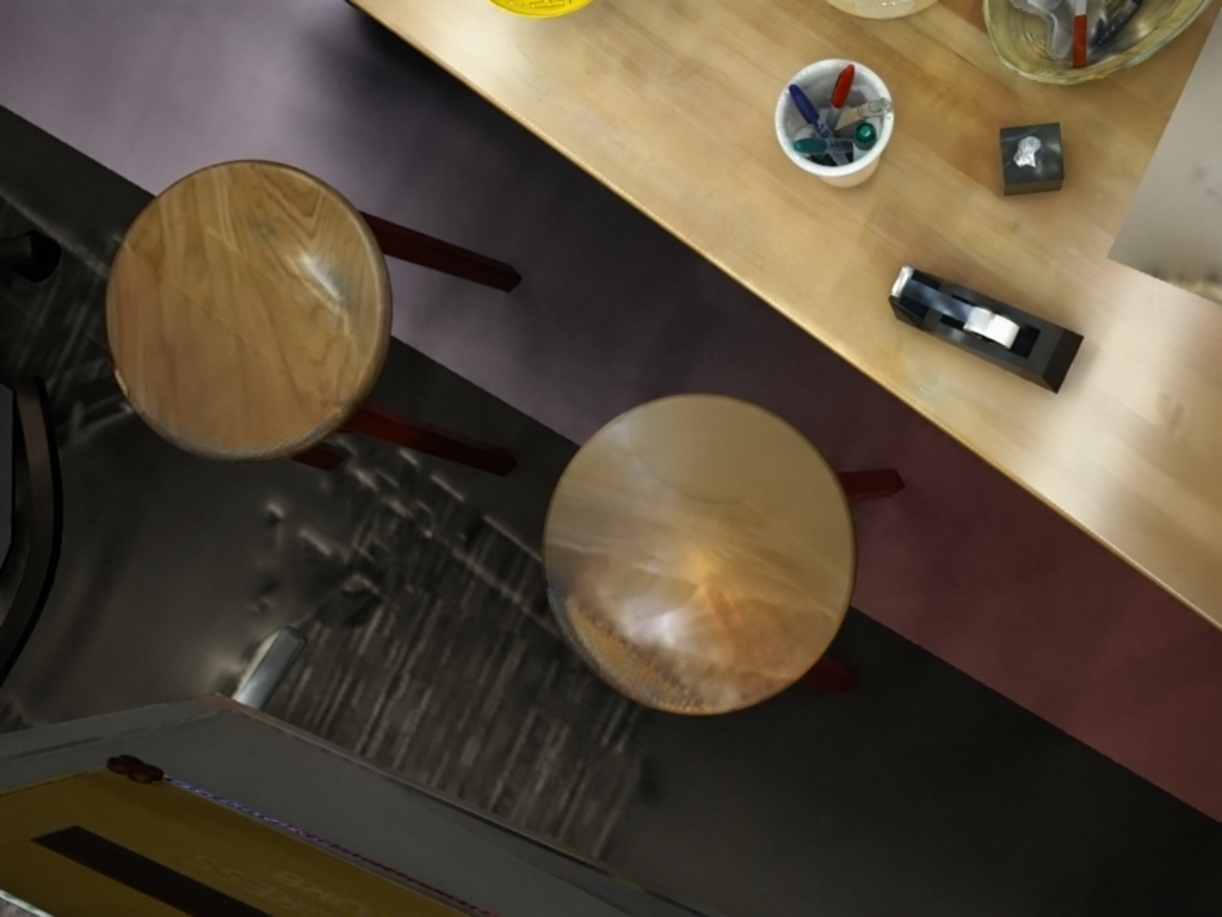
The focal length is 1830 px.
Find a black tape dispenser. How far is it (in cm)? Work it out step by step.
Location: (995, 324)
Opposite edges: (894, 285), (1070, 365)
Apparent span = sqrt((1070 - 894)**2 + (365 - 285)**2) = 193 px
Actual span ~ 15.6 cm
Depth = focal length * actual span / apparent span = 1830 * 15.6 / 193 = 147.9 cm
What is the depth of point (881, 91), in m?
1.415
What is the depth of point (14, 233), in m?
2.756
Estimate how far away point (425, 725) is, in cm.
259.5
